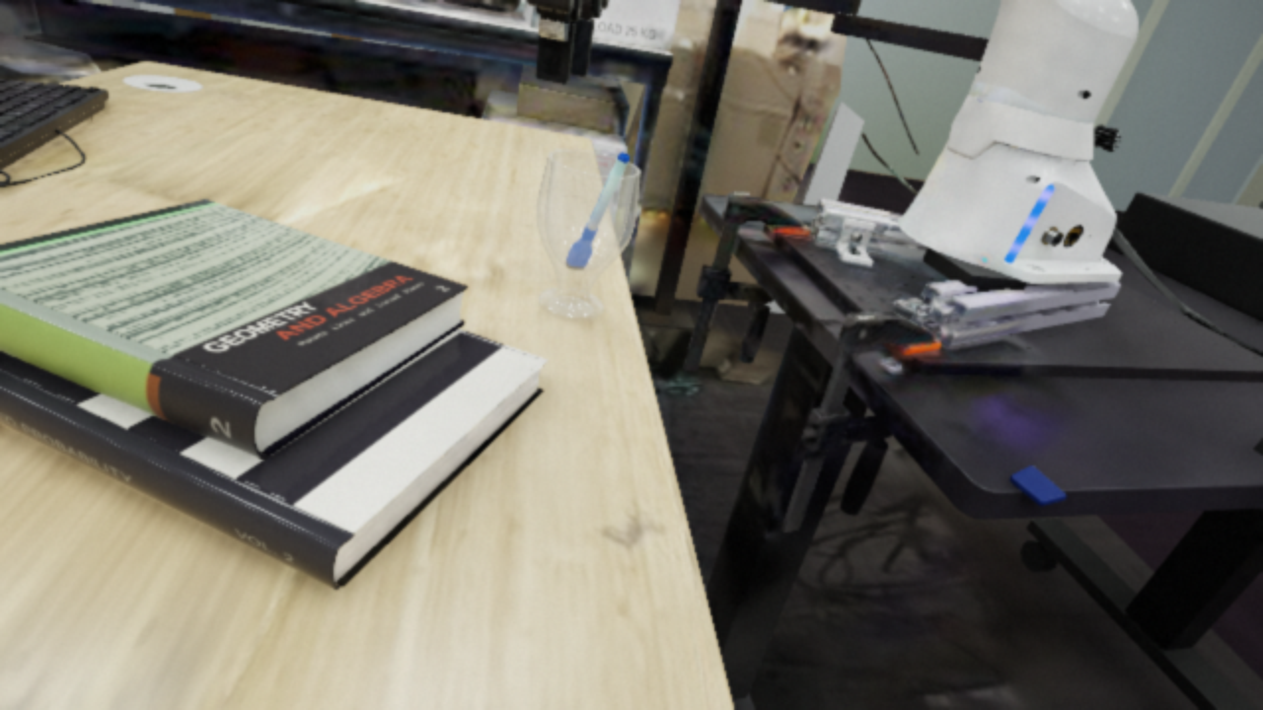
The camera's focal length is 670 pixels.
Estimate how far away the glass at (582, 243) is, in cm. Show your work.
Actual span ≈ 15.1 cm
Edge pixels: (574, 321), (593, 151)
Apparent span = √((593 - 574)² + (321 - 151)²) = 171 px
Distance from the camera = focal length · actual span / apparent span = 670 · 15.1 / 171 = 59.2 cm
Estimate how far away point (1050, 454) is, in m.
0.485
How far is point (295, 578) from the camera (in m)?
0.321
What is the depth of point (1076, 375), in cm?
60.7
